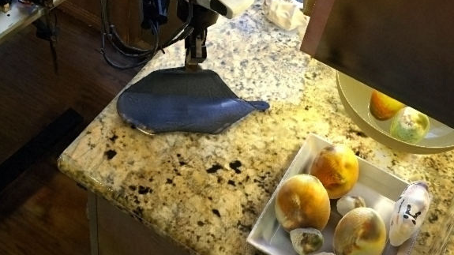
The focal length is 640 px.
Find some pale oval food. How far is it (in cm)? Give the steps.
Pixel: (362, 237)
Edges: (333, 239), (385, 239)
Apparent size = 385 - 333 = 52 px
Actual size ≈ 8.0 cm
Distance = focal length × actual size / apparent size = 640 × 8.0 / 52 = 98.5 cm
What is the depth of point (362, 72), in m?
0.66
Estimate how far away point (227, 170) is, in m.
1.15
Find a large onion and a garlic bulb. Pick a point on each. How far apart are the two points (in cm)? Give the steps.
Large onion: pixel (307, 211), depth ≈ 101.9 cm
Garlic bulb: pixel (305, 240), depth ≈ 101.9 cm
Gap across the image ≈ 4.6 cm
Depth gap = 101.9 - 101.9 = 0.0 cm
Total distance = √(gap across the image² + depth gap²) = √(4.6² + 0.0²) = 4.6 cm
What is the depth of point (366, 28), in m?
0.62
